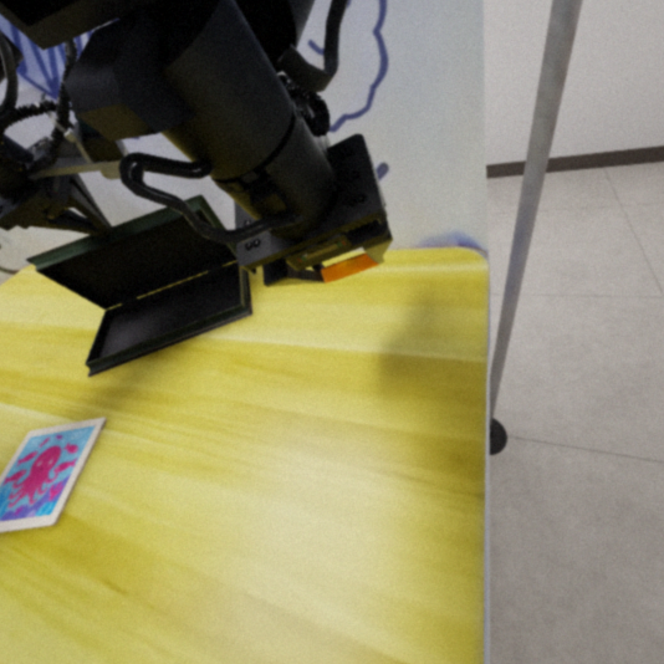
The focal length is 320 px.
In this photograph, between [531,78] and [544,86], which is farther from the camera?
[531,78]

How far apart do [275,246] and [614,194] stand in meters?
2.00

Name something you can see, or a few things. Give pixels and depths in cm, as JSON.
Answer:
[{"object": "puzzle tray", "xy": [49, 521], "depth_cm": 33.5}]

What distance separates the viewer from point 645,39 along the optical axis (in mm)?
1231

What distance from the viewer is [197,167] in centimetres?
13.9

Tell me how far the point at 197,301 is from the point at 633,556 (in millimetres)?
1075

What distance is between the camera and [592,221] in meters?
1.40

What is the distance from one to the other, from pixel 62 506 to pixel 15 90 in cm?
40.0

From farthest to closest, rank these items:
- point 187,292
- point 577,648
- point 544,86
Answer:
point 577,648 > point 187,292 > point 544,86

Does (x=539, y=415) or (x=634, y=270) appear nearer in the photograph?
(x=539, y=415)

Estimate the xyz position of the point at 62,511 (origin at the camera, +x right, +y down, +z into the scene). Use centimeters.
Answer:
(-26.8, 17.7, 34.2)

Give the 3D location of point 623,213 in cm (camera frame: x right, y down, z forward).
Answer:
(133.3, -55.1, 138.2)

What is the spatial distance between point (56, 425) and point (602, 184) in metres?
2.24

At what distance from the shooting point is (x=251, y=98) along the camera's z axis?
12.3cm

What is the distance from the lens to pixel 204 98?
11.4cm

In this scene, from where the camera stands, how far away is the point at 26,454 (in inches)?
15.74

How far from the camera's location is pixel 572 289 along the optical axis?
47.54 inches

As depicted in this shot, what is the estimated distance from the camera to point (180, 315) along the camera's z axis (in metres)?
0.50
